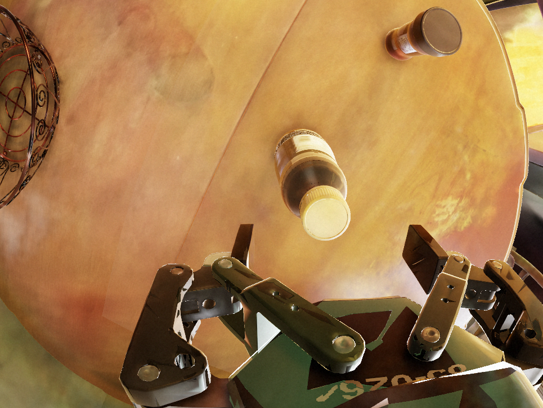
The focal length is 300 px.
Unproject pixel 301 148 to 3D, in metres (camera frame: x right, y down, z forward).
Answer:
(0.027, -0.050, 0.266)

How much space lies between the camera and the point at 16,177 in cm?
39.6

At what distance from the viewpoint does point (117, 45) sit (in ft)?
1.082

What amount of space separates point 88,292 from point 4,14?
0.492m

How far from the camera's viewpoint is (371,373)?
2.57 inches

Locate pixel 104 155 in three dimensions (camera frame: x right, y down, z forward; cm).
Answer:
(-24.2, -7.2, 38.5)

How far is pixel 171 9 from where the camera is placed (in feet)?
1.035

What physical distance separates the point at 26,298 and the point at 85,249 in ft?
0.929

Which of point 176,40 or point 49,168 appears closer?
point 176,40

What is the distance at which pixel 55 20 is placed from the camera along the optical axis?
0.307m

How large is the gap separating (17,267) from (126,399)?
439 millimetres

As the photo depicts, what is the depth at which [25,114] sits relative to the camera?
1.173ft

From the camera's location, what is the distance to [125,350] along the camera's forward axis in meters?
0.532

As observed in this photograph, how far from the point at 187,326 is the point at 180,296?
22 millimetres

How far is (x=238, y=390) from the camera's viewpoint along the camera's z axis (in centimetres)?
6.3

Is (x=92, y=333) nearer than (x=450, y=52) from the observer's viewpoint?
No

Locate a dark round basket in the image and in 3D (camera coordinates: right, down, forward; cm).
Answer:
[13, 195], at (-33.2, -1.2, 28.3)

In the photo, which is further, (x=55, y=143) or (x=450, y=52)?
(x=55, y=143)
